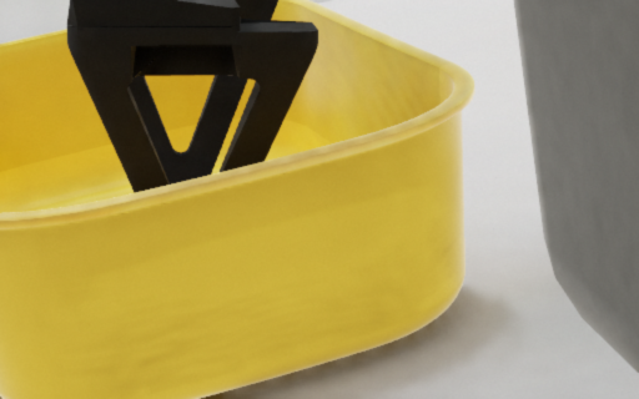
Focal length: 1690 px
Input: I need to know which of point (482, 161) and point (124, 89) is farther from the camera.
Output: Point (482, 161).
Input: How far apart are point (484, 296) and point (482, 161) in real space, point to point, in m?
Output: Roughly 0.130 m.
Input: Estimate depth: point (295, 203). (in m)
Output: The camera is 0.429 m from point (295, 203).
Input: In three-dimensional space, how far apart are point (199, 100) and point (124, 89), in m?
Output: approx 0.187 m
